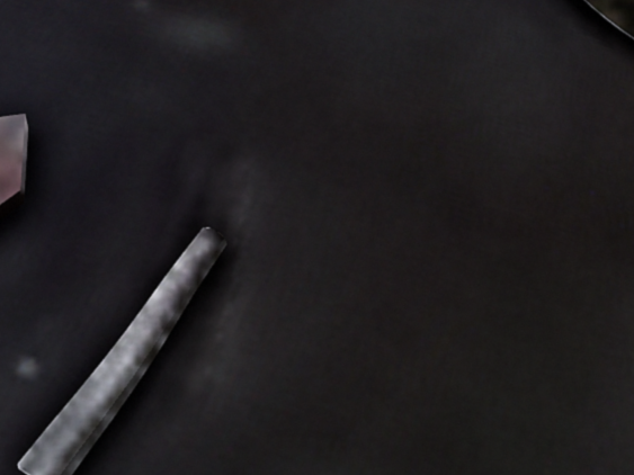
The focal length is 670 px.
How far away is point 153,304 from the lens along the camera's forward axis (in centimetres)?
16.7

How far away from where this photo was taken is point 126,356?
0.521 feet

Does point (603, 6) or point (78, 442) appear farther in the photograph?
point (603, 6)

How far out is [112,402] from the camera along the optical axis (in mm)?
154

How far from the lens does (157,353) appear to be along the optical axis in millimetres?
165

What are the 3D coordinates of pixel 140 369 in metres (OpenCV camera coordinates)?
(-0.042, 0.032, 0.160)

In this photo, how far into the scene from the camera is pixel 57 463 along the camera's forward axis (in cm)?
14.5

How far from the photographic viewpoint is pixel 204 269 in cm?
17.6

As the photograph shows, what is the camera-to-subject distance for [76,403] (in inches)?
5.99

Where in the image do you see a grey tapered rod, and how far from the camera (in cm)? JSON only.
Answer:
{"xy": [90, 404], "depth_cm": 15.2}

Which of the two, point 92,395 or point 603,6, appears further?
point 603,6

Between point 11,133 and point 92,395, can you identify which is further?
point 11,133

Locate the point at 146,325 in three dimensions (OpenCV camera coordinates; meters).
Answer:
(-0.041, 0.022, 0.164)

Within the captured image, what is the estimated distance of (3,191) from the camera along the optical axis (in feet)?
0.606
